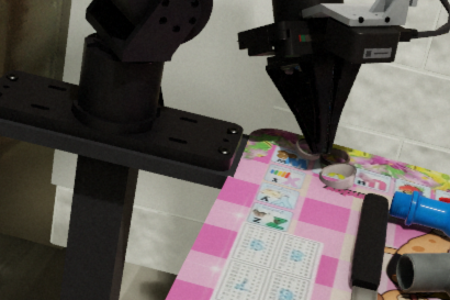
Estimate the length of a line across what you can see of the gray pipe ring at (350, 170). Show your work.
Actual span ≈ 2.9 cm
Edge pixels: (319, 176), (355, 176)
Span in the image = 355 - 319 = 36 px
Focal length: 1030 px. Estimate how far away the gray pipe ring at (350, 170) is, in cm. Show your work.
Depth = focal length × actual span / span in the image = 1030 × 2.9 / 36 = 83.0 cm
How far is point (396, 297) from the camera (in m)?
0.69
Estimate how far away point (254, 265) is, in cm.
69.0
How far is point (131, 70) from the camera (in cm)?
77.2
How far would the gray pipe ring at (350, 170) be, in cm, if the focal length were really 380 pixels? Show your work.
Depth = focal length × actual span / span in the image = 380 × 2.9 / 36 = 30.6 cm
